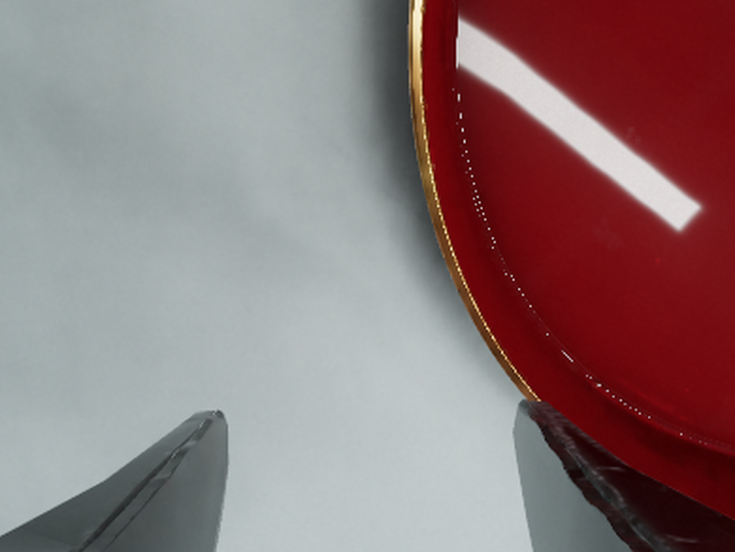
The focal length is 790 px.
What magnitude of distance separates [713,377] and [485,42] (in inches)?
4.94

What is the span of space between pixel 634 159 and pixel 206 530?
14.5 centimetres

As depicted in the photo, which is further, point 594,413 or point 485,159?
point 594,413

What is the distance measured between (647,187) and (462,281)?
6.1cm

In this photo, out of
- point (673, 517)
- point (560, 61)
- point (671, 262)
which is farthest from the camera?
point (671, 262)

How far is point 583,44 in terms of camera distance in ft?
0.648

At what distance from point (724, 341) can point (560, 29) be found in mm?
108

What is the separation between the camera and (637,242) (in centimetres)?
22.1

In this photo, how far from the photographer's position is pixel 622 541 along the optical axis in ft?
0.279

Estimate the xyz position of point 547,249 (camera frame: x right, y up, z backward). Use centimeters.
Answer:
(5.0, 0.7, -22.1)

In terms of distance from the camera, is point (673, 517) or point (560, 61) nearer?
point (673, 517)

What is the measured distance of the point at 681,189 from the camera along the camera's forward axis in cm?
21.4

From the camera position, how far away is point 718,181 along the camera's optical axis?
214mm

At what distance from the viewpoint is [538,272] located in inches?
8.83

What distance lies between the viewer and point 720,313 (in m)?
0.231

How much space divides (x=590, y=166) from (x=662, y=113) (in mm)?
22

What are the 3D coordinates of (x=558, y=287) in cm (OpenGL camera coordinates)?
(5.5, -0.3, -22.6)

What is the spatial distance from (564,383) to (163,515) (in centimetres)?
14.8

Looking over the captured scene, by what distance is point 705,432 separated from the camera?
0.250 meters

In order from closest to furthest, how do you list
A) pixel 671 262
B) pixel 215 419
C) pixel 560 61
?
pixel 215 419 < pixel 560 61 < pixel 671 262

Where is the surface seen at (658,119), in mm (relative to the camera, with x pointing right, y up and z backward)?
(76, 41, -206)

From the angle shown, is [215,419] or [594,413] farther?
[594,413]

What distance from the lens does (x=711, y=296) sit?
229mm
